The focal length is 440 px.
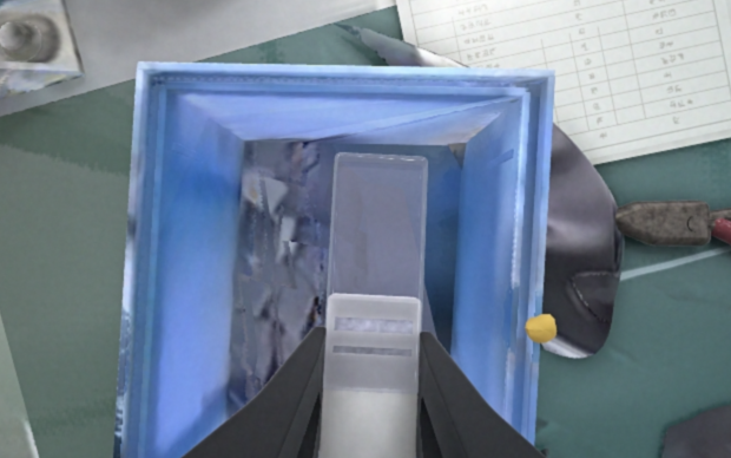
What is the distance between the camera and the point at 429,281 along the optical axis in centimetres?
19.1

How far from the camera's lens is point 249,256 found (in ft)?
0.629

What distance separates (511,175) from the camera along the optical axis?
12.7cm

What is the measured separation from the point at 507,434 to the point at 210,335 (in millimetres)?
128

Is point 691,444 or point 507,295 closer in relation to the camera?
point 507,295

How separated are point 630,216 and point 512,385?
10.6 centimetres

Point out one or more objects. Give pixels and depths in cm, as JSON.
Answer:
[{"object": "white knife blade pack", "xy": [374, 404], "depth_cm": 10.0}, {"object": "printed paper sheet", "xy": [630, 154], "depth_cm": 19.2}, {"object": "red handled pliers", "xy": [677, 220], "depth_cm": 18.5}]

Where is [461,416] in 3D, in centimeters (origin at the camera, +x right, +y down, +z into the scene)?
(1.5, 2.9, 6.8)

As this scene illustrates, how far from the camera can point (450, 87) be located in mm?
122

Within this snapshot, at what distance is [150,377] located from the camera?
0.123 m

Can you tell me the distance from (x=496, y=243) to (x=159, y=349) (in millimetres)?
104

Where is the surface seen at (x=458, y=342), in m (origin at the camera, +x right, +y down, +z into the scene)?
(0.037, 0.046, 0.178)

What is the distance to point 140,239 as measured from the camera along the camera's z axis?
12.4 centimetres

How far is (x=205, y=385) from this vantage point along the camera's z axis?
0.535 ft

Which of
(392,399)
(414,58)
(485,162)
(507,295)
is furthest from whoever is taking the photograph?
(414,58)

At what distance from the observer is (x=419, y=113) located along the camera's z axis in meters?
0.142

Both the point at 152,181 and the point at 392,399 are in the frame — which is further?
the point at 152,181

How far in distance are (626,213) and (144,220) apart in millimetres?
182
